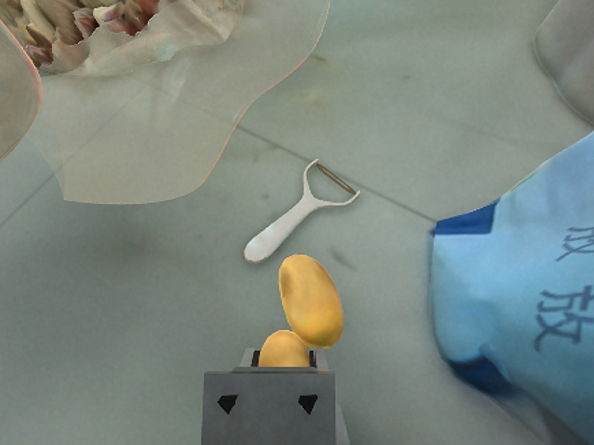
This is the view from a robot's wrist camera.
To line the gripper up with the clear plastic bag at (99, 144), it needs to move one hundred eighty-five millimetres left.
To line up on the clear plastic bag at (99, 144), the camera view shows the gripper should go up.
